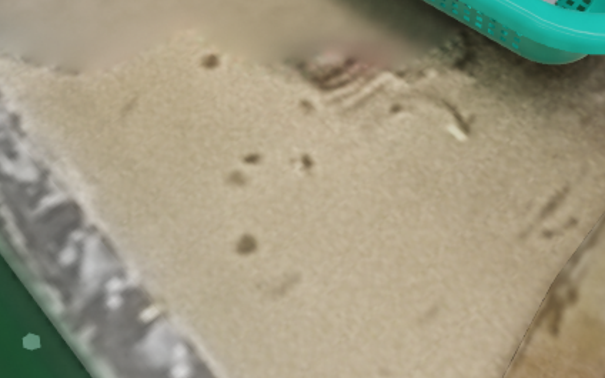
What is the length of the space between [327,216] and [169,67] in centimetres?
8.7

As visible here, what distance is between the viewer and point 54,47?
34.4 cm

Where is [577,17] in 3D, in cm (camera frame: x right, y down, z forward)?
(8.6, -5.4, 28.2)

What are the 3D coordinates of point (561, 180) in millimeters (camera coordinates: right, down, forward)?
(90, -3, 319)

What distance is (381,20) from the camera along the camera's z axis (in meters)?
0.350

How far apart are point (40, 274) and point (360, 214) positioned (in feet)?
0.369

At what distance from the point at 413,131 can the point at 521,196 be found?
4.4cm

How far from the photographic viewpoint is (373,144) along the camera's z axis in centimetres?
32.5

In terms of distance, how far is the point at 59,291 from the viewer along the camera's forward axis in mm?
298

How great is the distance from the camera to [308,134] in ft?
1.071

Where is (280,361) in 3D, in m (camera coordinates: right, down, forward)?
(-0.007, 0.055, 0.289)

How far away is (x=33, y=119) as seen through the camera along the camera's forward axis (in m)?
0.329

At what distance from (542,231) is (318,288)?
0.079 meters

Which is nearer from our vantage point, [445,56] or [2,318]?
[2,318]

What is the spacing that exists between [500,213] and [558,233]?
0.020 metres

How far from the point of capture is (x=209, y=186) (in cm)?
31.7

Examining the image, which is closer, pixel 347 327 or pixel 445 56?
pixel 347 327

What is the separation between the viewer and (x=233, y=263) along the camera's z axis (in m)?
0.304

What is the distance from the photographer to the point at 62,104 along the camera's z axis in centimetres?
33.2

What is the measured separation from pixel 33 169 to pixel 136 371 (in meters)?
0.086
